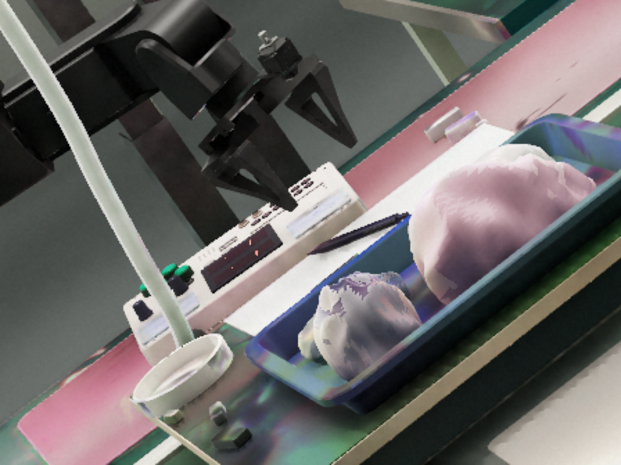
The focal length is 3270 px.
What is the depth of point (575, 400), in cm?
247.2
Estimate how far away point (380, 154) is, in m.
3.35
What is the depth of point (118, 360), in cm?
326.1
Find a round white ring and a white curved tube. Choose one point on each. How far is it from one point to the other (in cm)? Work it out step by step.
Round white ring: at (162, 393), depth ≈ 279.9 cm
White curved tube: at (82, 157), depth ≈ 286.0 cm
Gap in the image plane ≈ 21.7 cm
Depth gap = 286.0 - 279.9 = 6.1 cm
Total distance = √(gap in the image plane² + depth gap²) = √(21.7² + 6.1²) = 22.5 cm
